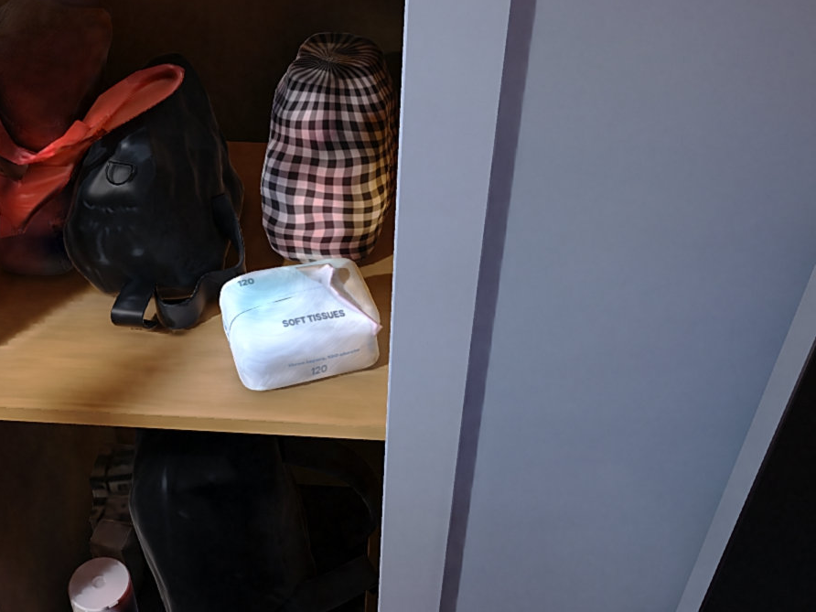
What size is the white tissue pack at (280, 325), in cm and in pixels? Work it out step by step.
True size ≈ 14.3 cm
Opposite edges: (227, 338), (375, 304)
Apparent size = √((375 − 227)² + (338 − 304)²) = 152 px
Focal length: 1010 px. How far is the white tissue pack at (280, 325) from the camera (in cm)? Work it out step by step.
Distance from the camera = focal length × true size / apparent size = 1010 × 14.3 / 152 = 95.0 cm
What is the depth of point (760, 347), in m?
0.711
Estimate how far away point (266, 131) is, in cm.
127.9
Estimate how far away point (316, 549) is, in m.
1.514
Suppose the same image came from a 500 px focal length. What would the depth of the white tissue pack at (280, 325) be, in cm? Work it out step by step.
Distance from the camera = focal length × true size / apparent size = 500 × 14.3 / 152 = 47.0 cm
